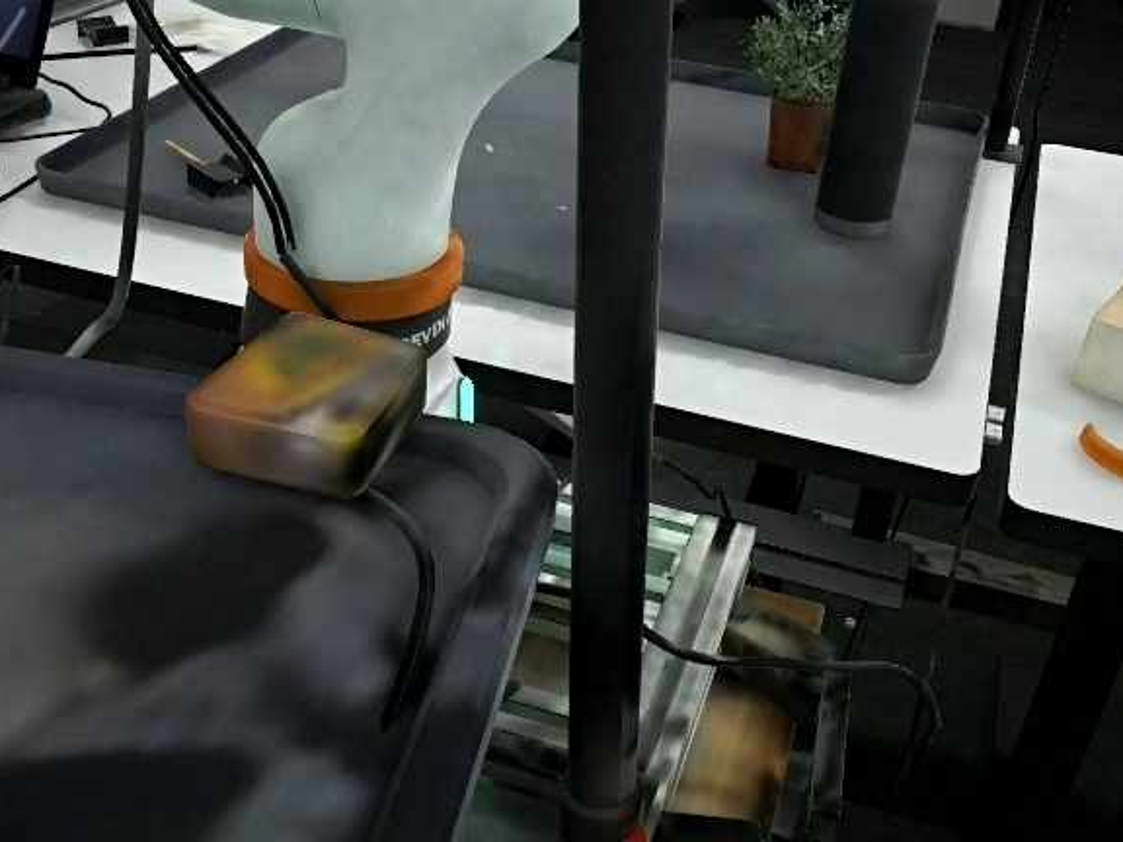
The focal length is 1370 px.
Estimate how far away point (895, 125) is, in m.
1.200
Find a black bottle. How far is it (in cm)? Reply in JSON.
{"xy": [888, 82], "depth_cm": 117.7}
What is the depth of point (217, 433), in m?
0.578
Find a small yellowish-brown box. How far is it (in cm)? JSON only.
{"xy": [316, 369], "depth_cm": 60.0}
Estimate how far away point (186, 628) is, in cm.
51.0
